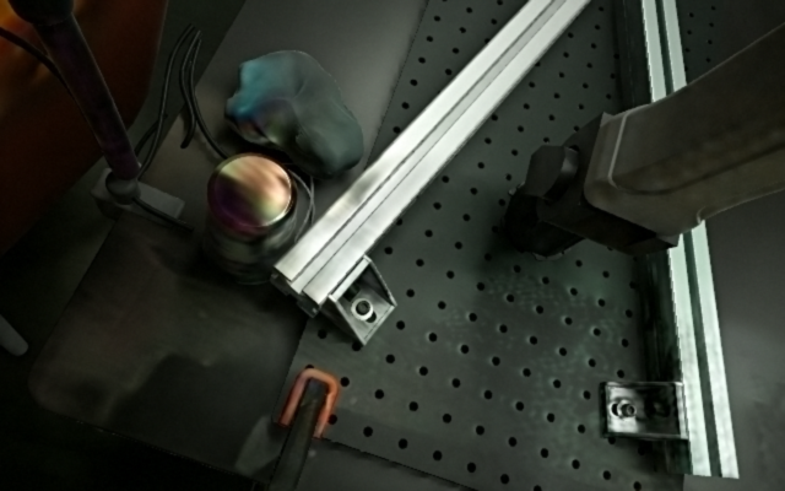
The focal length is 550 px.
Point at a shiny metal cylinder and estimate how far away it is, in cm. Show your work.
Pixel: (250, 239)
Endpoints: (205, 215), (295, 222)
Size in pixels = sqrt((295 - 205)**2 + (222 - 215)**2) = 90 px
Real size ~ 5.3 cm
Depth = focal length * real size / size in pixels = 550 * 5.3 / 90 = 32.4 cm
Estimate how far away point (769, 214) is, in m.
0.544
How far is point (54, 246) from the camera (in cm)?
108.4
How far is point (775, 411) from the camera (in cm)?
47.1
